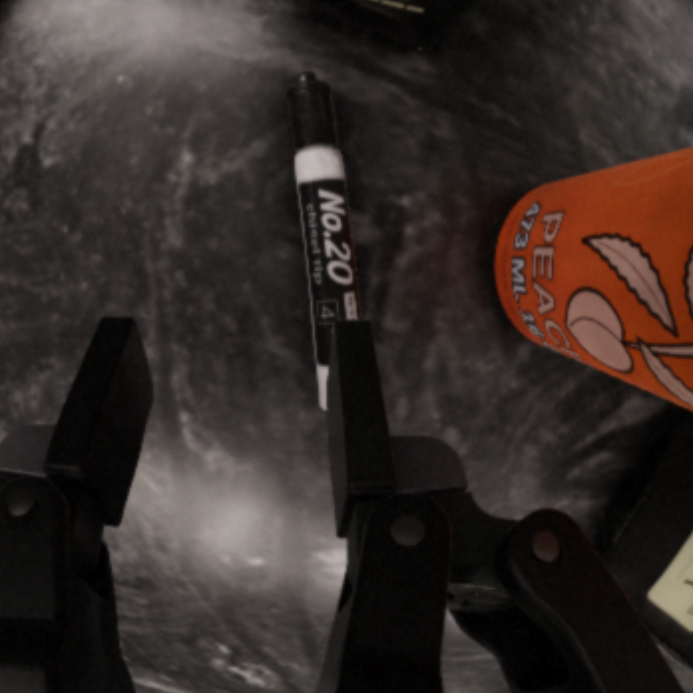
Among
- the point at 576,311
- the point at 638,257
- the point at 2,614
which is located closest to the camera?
the point at 2,614

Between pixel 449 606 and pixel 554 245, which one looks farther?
pixel 554 245

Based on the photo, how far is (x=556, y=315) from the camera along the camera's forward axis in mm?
127

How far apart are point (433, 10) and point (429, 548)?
0.17m

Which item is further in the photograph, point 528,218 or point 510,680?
point 528,218

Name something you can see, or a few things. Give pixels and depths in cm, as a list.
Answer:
- white marker [325, 279]: 15.2 cm

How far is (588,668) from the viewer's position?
0.144 feet

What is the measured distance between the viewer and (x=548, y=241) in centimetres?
12.5

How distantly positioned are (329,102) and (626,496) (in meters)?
0.22

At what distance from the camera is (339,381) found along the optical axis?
79 millimetres

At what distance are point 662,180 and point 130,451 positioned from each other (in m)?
0.13

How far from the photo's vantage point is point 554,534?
0.06 metres

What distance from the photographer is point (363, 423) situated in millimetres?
72

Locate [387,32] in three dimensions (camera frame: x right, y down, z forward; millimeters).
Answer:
(20, -118, 144)

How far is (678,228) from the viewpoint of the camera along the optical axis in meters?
0.07

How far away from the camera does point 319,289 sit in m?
0.15

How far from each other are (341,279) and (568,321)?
0.07m

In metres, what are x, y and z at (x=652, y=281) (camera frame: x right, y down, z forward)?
(0.065, -0.011, 0.081)
